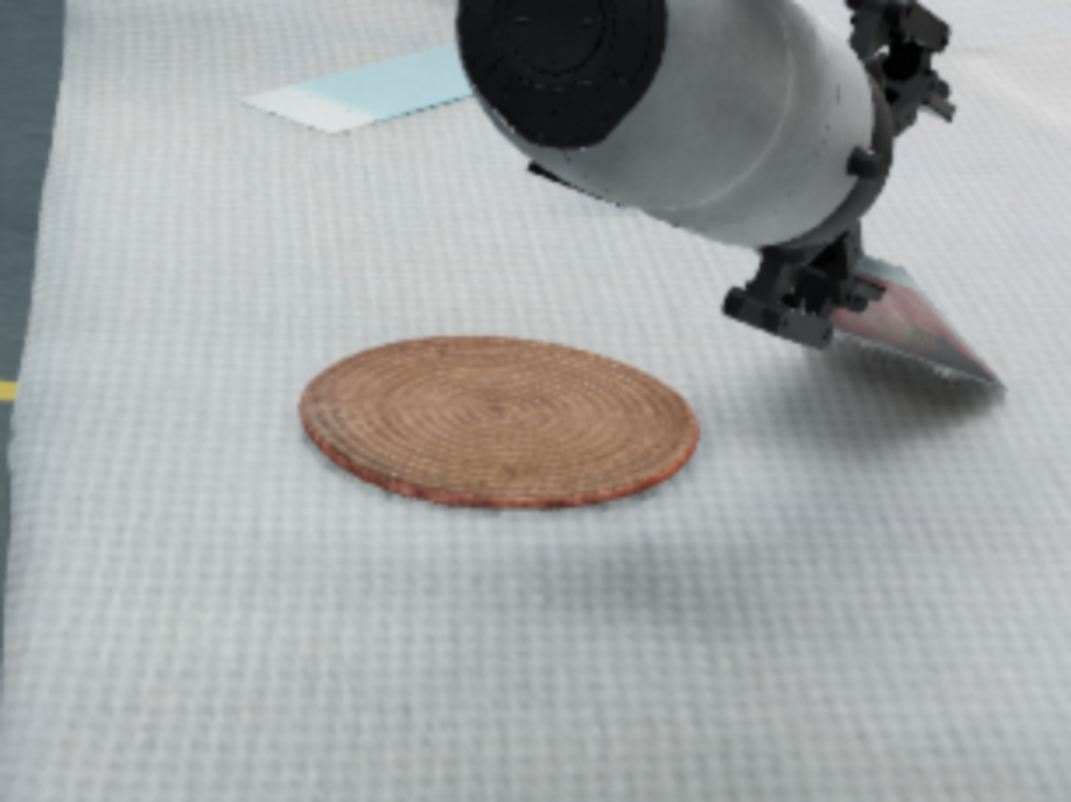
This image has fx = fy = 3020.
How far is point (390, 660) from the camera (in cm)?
102.5
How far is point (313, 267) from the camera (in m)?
1.351
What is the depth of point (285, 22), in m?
1.691
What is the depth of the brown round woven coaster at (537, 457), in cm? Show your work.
Physical span ≈ 15.9 cm
Edges: (301, 423), (699, 423)
Apparent span = 699 - 301 = 398 px
Distance = focal length · physical span / apparent span = 3020 · 15.9 / 398 = 120.6 cm
